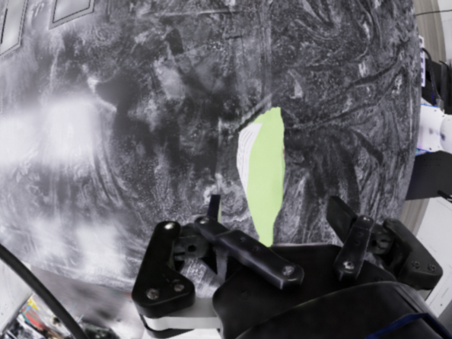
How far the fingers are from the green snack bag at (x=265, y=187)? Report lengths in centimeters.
4.2 cm

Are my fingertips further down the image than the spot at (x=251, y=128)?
yes

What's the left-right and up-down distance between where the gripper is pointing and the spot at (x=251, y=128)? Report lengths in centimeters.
1.0 cm left, 4.3 cm up

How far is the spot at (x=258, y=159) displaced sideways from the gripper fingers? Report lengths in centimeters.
0.9 cm left

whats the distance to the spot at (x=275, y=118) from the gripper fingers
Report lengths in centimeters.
7.7 cm

